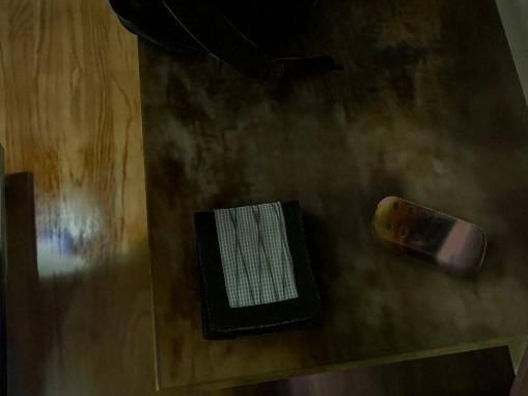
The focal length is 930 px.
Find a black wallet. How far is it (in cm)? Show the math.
Position in the image: (255, 298)
Opposite edges: (246, 206), (263, 334)
Size in pixels = √((263 - 246)² + (334 - 206)²) = 129 px
Real size ≈ 10.8 cm
Depth = focal length × real size / size in pixels = 930 × 10.8 / 129 = 77.9 cm
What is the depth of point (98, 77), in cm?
187.5
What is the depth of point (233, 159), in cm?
83.6
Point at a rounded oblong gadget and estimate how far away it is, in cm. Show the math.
Position in the image: (454, 255)
Opposite edges: (373, 216), (484, 256)
Size in pixels = √((484 - 373)² + (256 - 216)²) = 118 px
Real size ≈ 9.7 cm
Depth = focal length × real size / size in pixels = 930 × 9.7 / 118 = 76.4 cm
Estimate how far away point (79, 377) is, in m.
1.564
